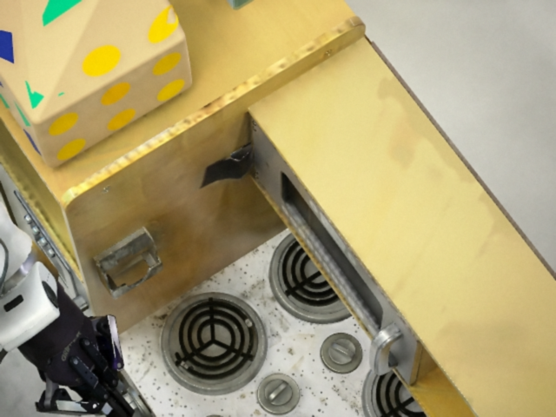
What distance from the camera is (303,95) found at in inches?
78.11

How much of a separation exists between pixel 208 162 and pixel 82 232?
6.44 inches

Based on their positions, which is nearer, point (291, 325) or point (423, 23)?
point (291, 325)

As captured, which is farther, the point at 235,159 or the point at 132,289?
the point at 132,289

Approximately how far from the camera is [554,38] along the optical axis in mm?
3115

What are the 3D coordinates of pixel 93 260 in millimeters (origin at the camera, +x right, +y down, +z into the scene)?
(-208, 58, 2068)

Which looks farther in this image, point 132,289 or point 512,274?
point 132,289

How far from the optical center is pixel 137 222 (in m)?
2.057

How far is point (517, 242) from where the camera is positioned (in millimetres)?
1917

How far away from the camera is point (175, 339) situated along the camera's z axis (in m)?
2.315

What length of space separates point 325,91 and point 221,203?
0.808 ft

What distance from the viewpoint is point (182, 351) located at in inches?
90.73

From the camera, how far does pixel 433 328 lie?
188.2 cm

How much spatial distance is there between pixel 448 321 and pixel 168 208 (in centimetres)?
37.5

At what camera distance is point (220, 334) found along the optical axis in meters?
2.317

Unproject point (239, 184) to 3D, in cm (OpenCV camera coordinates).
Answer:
(-4.5, -2.8, 214.9)

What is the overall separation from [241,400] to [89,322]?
0.462m
